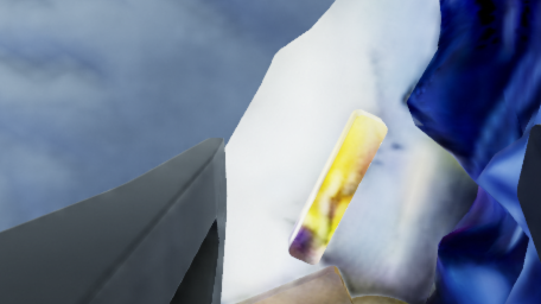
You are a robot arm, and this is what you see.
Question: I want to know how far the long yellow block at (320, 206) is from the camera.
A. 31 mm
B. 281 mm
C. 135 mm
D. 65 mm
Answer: B

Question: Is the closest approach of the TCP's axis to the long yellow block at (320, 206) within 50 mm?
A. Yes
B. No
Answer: B

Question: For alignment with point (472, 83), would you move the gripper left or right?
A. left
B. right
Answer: B

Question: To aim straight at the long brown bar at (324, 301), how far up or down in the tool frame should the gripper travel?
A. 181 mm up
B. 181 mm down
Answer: B

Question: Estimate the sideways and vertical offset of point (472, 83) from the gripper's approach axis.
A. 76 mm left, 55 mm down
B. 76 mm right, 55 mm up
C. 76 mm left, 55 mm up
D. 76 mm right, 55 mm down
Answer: D

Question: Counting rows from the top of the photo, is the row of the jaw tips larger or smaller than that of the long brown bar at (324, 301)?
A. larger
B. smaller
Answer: B

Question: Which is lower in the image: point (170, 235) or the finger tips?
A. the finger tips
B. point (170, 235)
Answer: B

